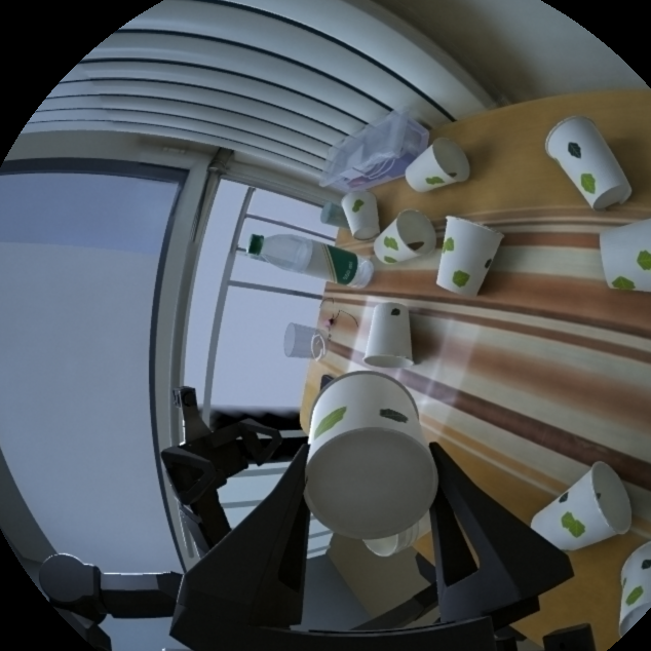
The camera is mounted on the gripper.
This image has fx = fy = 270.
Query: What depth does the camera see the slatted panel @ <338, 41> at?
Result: 9.5 in
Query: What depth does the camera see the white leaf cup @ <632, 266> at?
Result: 4.3 in
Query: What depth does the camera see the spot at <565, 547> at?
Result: 4.1 in
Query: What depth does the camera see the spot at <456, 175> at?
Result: 13.4 in
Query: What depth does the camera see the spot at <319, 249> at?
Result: 17.3 in
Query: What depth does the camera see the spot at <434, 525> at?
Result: 3.2 in
